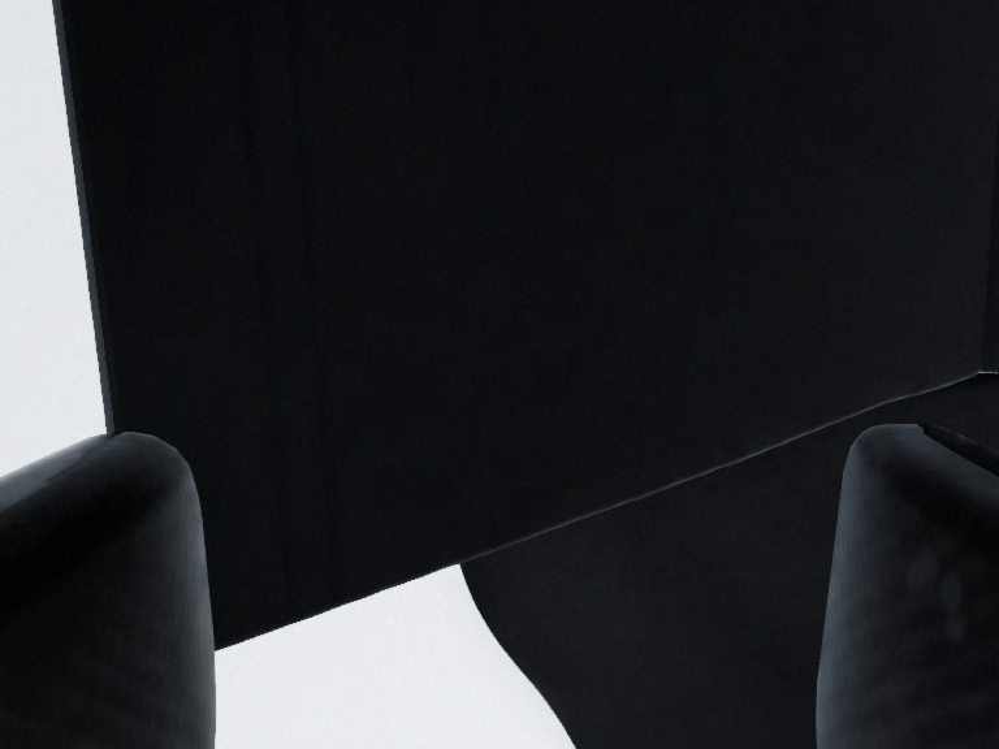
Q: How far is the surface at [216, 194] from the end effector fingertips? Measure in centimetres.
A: Estimated at 4.9 centimeters.
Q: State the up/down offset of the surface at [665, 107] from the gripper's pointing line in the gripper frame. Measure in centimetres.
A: It's 1.5 centimeters up.
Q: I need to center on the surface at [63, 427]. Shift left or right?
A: Easy: left.
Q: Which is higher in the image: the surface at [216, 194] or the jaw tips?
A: In the image, the surface at [216, 194] appears higher than the jaw tips.
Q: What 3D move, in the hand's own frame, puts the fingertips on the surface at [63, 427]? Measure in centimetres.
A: Move 9.0 centimeters left, 6.4 centimeters down and 16.5 centimeters forward.
